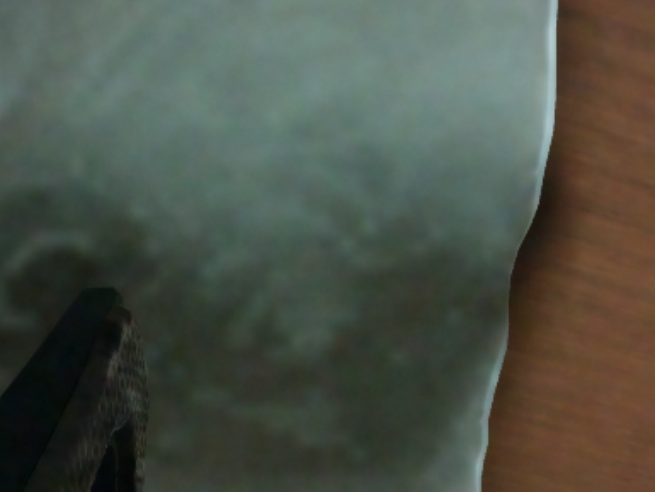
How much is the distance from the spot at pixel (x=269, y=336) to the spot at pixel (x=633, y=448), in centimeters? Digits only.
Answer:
6.6
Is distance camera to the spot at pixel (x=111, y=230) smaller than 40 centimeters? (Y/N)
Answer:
Y.
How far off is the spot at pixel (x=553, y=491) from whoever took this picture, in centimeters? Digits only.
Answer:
20.4
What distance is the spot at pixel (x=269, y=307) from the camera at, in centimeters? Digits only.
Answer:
16.3
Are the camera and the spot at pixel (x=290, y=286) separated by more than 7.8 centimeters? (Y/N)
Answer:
Y.
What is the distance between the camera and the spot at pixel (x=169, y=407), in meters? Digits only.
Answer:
0.176
